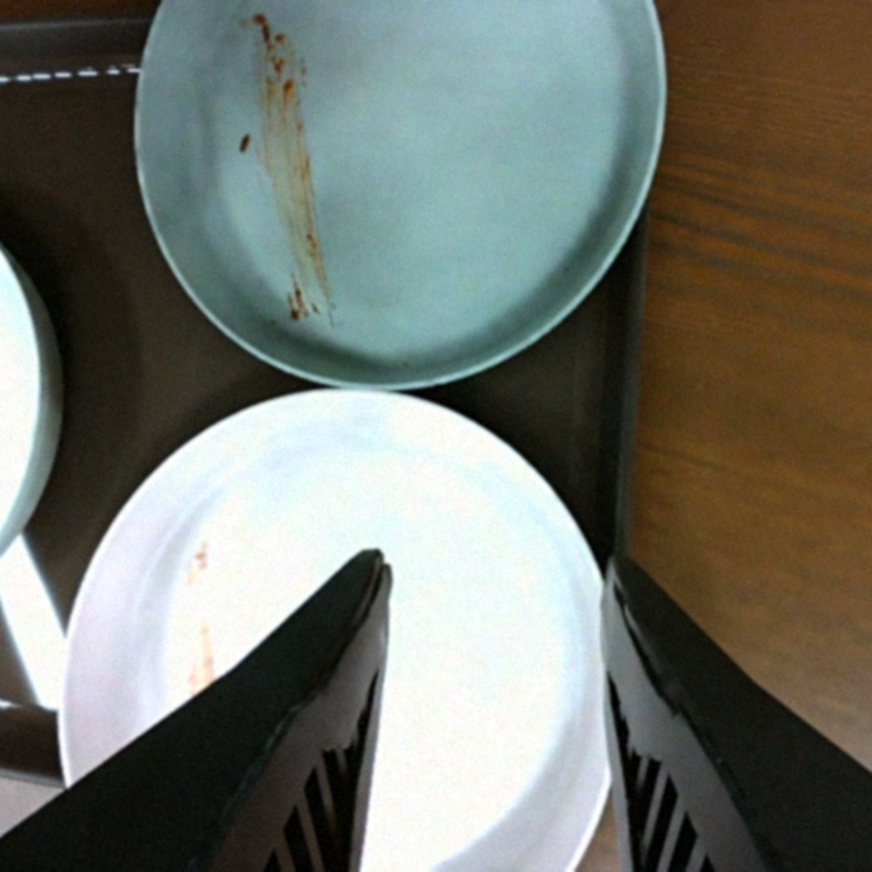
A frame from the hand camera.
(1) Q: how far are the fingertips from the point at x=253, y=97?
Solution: Something like 22.2 centimetres.
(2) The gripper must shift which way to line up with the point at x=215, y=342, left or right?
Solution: Confirmed: left.
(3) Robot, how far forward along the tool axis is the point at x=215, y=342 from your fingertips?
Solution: Roughly 14.9 centimetres.
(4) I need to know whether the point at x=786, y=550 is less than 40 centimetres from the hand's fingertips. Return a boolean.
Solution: True
